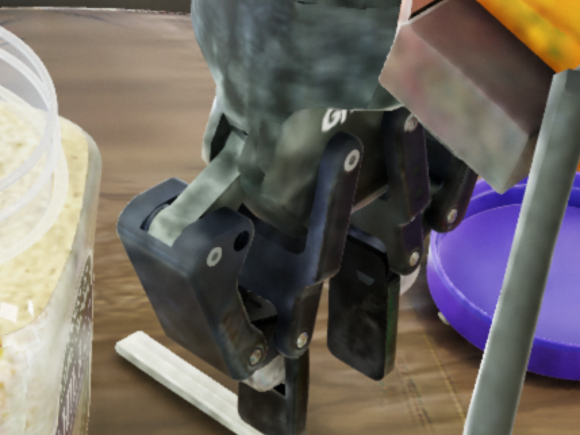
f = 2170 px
At what distance from the camera does the surface at (288,147) appear? Round it. Reply in plain English.
About 0.55 meters from the camera.
I'd like to know which is nearer the camera: the surface at (556,64) or the surface at (185,145). Reply in plain English.
The surface at (556,64) is closest.
the surface at (556,91) vs the surface at (321,180), which is further away
Reply in plain English.
The farther one is the surface at (321,180).
